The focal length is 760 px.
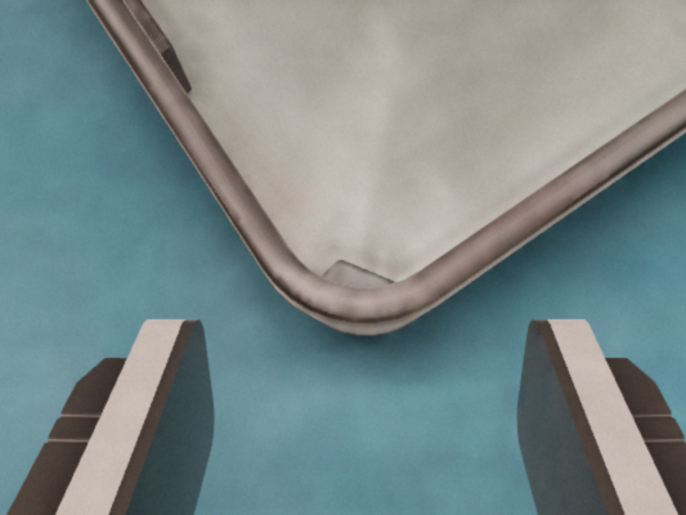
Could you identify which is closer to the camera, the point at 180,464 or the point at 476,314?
the point at 180,464

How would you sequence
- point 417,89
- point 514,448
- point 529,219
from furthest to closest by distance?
1. point 417,89
2. point 514,448
3. point 529,219

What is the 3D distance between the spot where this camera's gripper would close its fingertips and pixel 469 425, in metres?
0.067

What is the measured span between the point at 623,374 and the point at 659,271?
3.36 inches

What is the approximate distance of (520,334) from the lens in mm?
167

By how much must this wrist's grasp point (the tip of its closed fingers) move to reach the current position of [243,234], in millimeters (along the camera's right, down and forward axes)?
(-21, -23, 33)

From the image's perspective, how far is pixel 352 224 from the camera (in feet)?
0.567

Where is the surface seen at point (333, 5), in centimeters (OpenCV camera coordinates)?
(-0.2, -6.3, 18.9)

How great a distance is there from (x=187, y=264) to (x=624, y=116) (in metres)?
0.109

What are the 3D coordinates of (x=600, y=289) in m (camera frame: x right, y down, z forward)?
(0.058, 0.007, 0.170)

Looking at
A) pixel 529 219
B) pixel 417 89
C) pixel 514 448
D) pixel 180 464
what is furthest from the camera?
pixel 417 89

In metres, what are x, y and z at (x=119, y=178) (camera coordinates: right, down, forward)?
(-0.053, -0.019, 0.181)

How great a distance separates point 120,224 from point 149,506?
109 mm

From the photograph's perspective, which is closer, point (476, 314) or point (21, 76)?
point (476, 314)

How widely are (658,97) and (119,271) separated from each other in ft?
0.438

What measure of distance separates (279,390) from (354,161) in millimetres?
55

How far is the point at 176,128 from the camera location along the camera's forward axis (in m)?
0.142

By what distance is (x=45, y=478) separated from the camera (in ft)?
0.267

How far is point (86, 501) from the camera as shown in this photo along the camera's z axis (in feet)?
0.240

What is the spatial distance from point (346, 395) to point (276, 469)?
0.85 inches

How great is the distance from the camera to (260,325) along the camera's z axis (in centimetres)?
17.0

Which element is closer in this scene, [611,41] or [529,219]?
[529,219]

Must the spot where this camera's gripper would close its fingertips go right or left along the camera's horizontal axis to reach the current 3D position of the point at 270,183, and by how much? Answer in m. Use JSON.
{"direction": "left", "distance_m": 0.020}

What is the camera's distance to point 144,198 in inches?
7.07

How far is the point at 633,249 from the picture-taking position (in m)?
0.172

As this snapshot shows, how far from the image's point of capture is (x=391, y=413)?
16.4cm

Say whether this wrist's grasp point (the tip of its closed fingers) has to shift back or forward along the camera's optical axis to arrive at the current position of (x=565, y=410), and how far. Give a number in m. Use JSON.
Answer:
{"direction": "back", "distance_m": 0.018}
